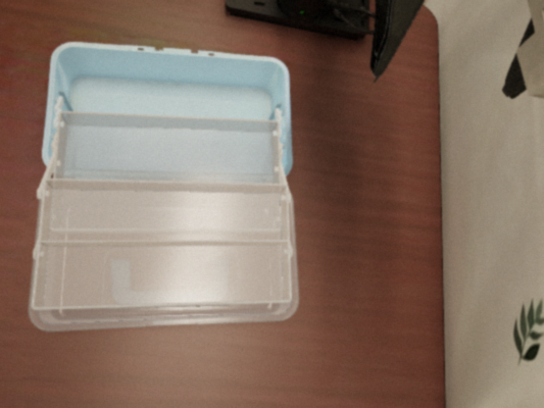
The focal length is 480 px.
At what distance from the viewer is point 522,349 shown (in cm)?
39.6

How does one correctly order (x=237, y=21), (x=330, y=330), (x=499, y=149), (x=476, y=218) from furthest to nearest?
1. (x=237, y=21)
2. (x=330, y=330)
3. (x=476, y=218)
4. (x=499, y=149)

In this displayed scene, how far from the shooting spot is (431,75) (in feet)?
2.27

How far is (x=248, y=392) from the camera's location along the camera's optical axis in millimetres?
526

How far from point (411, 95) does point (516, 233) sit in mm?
313

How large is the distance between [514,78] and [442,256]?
33.7 cm

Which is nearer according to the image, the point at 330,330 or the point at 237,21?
the point at 330,330

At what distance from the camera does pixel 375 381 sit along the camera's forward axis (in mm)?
554

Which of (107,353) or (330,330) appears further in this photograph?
(330,330)

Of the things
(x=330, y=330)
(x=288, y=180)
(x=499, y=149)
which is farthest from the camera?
(x=288, y=180)

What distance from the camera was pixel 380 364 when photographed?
1.840 feet

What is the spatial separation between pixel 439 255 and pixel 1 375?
509 mm

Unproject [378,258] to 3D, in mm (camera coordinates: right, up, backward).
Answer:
(132, -68, -597)

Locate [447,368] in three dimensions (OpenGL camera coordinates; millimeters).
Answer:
(211, -198, -576)

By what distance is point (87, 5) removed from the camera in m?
0.62

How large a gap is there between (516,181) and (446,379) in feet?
0.89

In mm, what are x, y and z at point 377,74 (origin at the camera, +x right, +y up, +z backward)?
(66, 81, -303)

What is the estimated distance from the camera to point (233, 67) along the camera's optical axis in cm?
58.0

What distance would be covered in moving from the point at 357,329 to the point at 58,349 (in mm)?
326

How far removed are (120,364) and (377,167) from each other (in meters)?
0.39

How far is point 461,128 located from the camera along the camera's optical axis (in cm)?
60.2

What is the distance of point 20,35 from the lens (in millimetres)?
590
